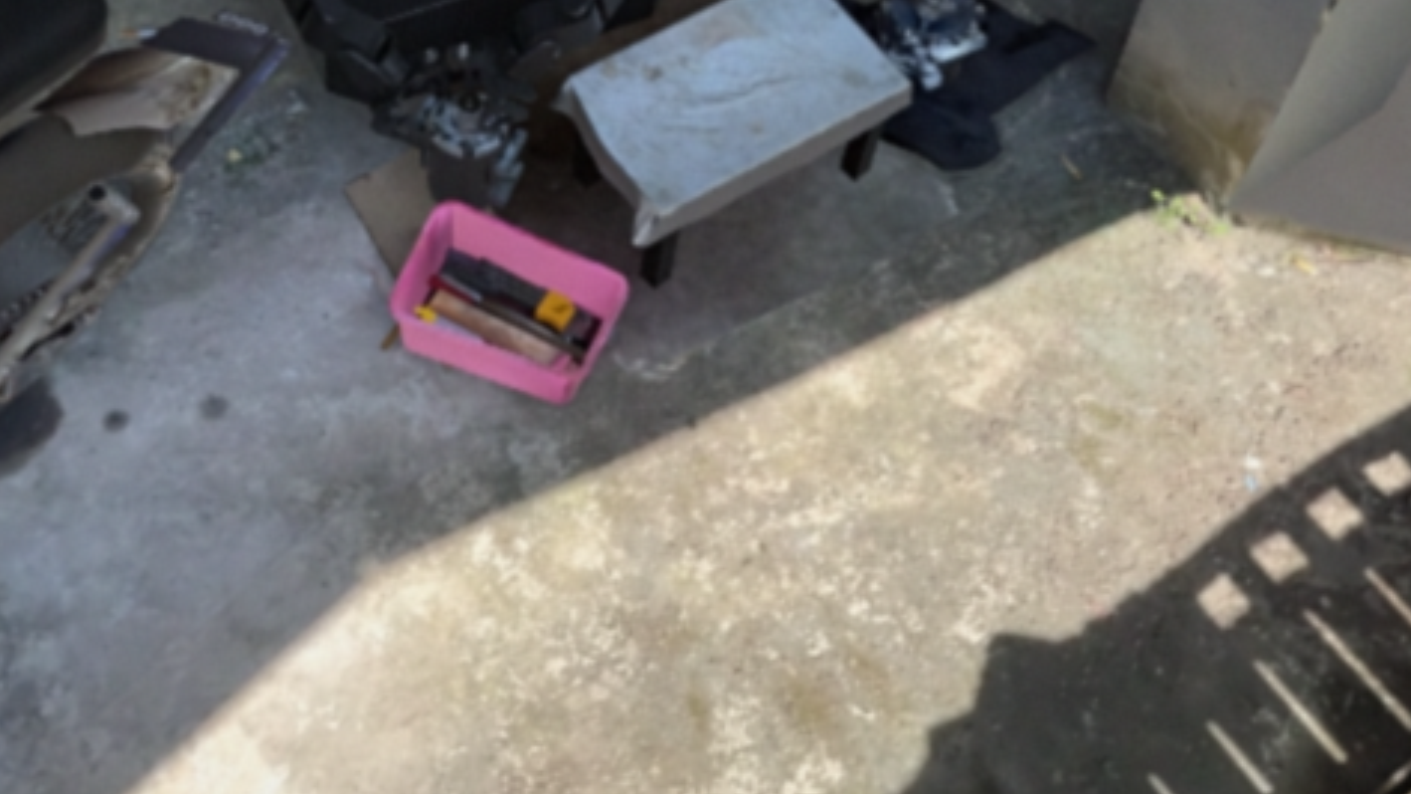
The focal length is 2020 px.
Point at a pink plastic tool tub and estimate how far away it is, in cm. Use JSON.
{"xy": [466, 231], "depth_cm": 301.4}
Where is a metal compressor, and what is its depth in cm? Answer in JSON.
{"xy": [947, 13], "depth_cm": 314.9}
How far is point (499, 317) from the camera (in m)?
2.98
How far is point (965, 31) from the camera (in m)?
3.15
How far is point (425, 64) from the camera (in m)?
2.93
